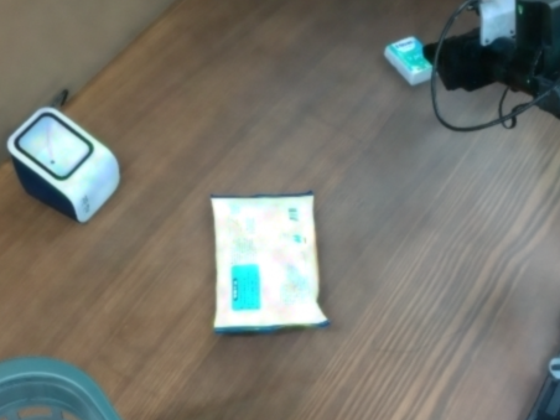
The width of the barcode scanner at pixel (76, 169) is 13.7 cm.
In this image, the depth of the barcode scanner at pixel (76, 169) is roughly 116.6 cm.
